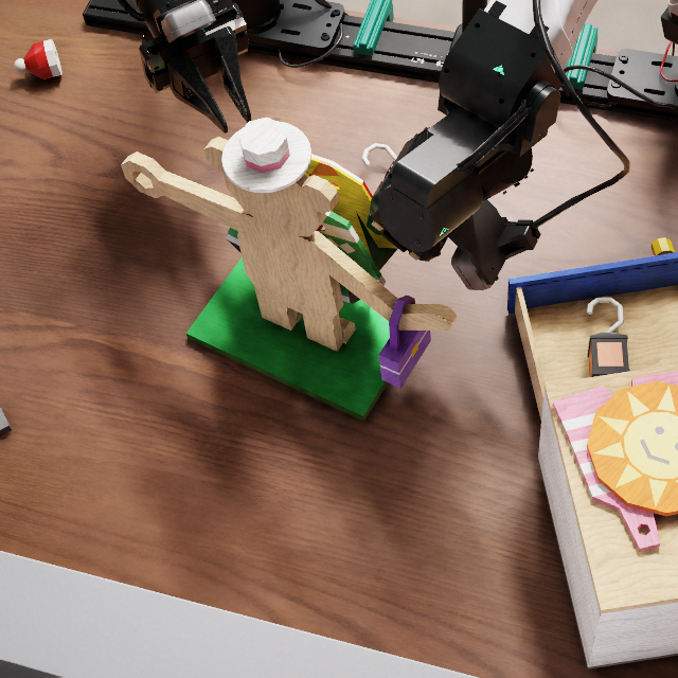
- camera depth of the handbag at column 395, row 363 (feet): 3.8
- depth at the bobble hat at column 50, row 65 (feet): 4.8
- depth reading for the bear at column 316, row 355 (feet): 4.1
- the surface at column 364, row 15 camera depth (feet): 4.8
